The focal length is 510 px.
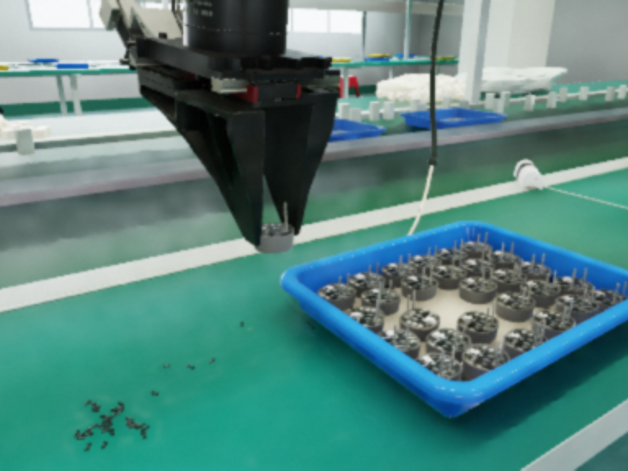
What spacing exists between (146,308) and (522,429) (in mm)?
263

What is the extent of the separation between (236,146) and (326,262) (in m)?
0.155

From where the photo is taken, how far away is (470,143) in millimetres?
1067

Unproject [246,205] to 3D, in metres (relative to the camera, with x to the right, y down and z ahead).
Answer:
(-0.038, -0.017, 0.288)

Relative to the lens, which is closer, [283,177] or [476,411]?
[476,411]

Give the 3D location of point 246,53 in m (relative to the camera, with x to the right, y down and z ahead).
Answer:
(-0.035, -0.095, 0.268)

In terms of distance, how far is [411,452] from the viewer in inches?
9.72

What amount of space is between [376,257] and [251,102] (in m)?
0.196

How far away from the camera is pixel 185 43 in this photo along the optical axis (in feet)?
0.914

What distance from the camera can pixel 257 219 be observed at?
285 millimetres

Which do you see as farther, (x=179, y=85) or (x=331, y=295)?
(x=331, y=295)

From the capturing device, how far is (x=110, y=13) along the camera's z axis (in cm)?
34.0

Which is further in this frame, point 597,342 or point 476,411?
point 597,342

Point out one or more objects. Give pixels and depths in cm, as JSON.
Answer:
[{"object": "round grey module", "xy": [277, 237], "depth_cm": 29.3}]

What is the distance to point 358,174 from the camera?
818 mm

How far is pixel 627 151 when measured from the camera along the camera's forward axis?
3.251 feet

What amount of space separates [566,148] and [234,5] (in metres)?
0.938

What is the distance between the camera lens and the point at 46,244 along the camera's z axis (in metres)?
0.536
